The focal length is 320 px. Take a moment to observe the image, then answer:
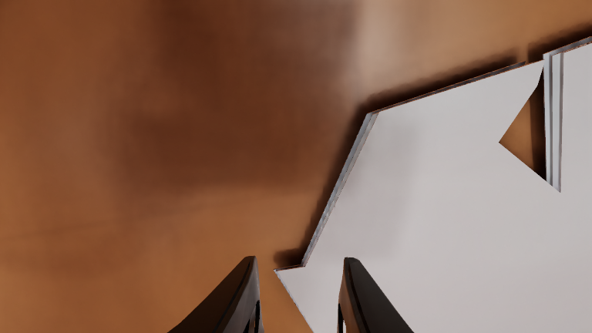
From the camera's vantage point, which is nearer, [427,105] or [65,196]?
[427,105]

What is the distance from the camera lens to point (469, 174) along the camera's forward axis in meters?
0.124

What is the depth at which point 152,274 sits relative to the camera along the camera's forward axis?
169mm

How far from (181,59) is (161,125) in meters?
0.028

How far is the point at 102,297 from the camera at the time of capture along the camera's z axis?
0.585 feet

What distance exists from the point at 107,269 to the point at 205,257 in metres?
0.053

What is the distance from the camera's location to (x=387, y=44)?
0.112 metres

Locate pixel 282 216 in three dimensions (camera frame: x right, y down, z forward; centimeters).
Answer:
(-0.6, 2.3, 14.9)

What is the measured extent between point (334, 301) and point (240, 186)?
0.076 metres

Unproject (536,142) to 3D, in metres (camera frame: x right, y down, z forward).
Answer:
(0.096, -0.010, 0.130)

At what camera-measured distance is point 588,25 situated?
10.8cm

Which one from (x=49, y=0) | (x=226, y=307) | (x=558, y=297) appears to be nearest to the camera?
(x=226, y=307)

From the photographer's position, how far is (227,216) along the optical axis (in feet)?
0.490

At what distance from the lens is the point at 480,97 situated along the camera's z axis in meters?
0.109

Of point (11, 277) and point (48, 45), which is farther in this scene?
point (11, 277)

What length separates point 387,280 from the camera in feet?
0.506

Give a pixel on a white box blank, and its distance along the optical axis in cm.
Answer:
(359, 133), 12.0 cm

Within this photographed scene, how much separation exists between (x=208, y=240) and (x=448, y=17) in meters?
0.135
